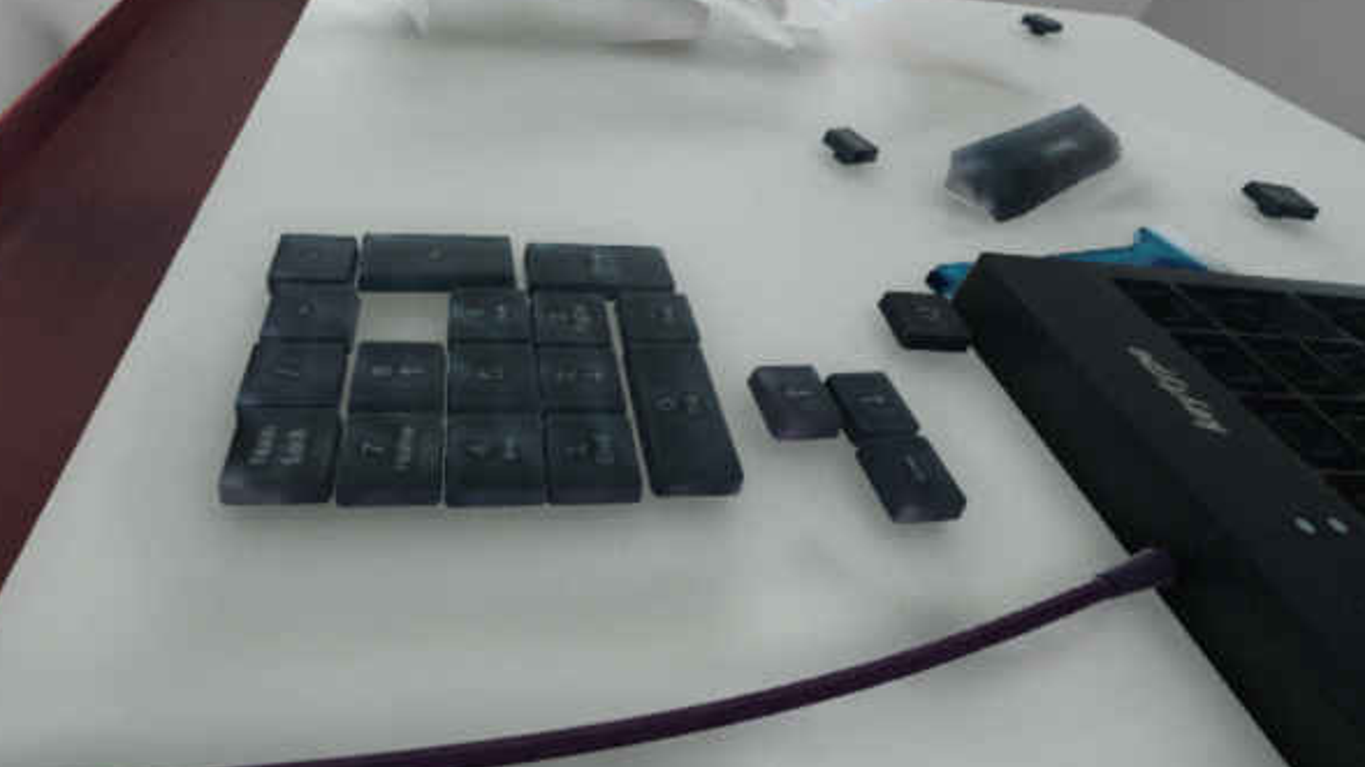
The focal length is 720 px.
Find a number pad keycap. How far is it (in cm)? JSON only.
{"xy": [511, 448], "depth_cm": 11.9}
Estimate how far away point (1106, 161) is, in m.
0.252
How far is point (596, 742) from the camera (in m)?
0.091
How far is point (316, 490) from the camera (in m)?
0.108
